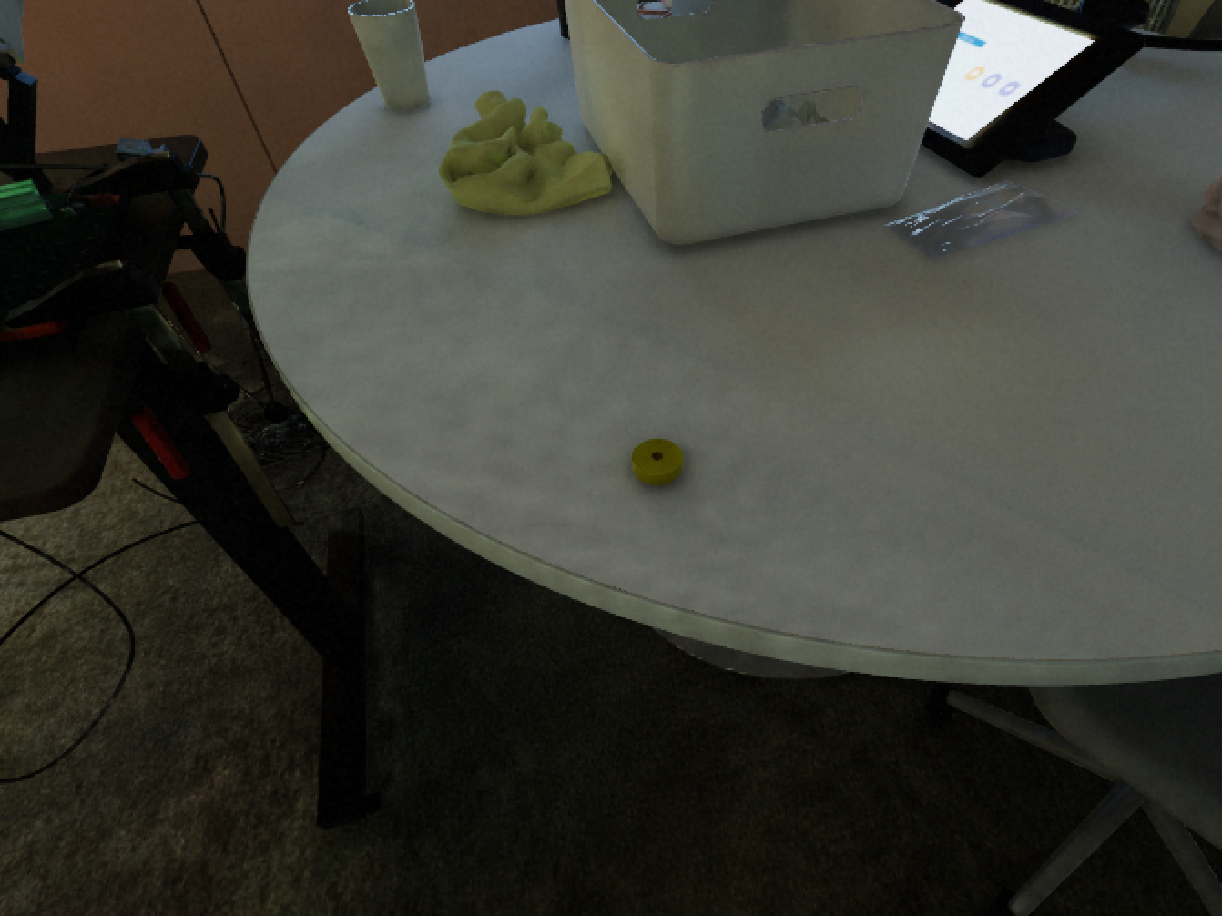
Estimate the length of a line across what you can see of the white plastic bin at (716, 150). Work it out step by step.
Real span ≈ 40.3 cm
Edges: (579, 107), (948, 62)
Apparent span = √((948 − 579)² + (107 − 62)²) = 372 px
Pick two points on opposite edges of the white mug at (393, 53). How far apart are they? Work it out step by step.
Real span ≈ 7.3 cm
Edges: (366, 58), (422, 48)
Apparent span = √((422 − 366)² + (58 − 48)²) = 57 px
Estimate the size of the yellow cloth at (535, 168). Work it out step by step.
Real span ≈ 17.3 cm
Edges: (453, 138), (606, 194)
Apparent span = √((606 − 453)² + (194 − 138)²) = 163 px
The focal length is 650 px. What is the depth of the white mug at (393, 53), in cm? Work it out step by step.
Depth = focal length × real span / apparent span = 650 × 7.3 / 57 = 83.2 cm
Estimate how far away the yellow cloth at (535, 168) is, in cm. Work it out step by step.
Depth = focal length × real span / apparent span = 650 × 17.3 / 163 = 69.0 cm
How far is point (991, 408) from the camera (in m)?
0.494
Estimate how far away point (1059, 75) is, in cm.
71.3
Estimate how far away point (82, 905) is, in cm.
94.3
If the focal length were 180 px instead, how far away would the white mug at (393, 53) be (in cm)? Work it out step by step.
Depth = focal length × real span / apparent span = 180 × 7.3 / 57 = 23.1 cm
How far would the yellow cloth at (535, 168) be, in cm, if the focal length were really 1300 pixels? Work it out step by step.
Depth = focal length × real span / apparent span = 1300 × 17.3 / 163 = 138.0 cm
